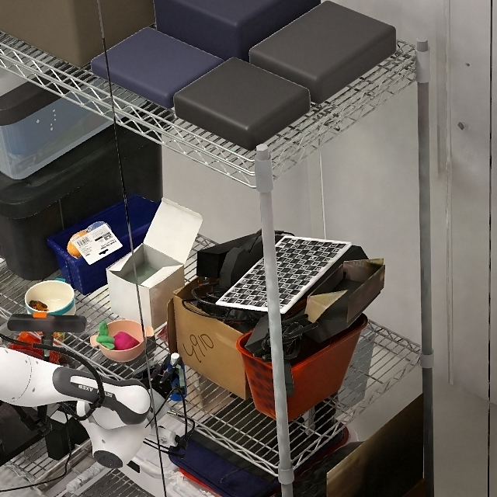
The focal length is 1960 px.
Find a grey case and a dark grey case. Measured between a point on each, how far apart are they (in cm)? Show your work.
Grey case: at (329, 30), depth ≈ 415.8 cm
Dark grey case: at (244, 111), depth ≈ 395.5 cm
Difference in the image plane ≈ 25.9 cm
Depth difference = 415.8 − 395.5 = 20.3 cm
Straight-line distance = √(difference in the image plane² + depth difference²) = √(25.9² + 20.3²) = 32.9 cm
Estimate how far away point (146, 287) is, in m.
4.767
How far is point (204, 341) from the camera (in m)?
4.616
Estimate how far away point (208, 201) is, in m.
6.056
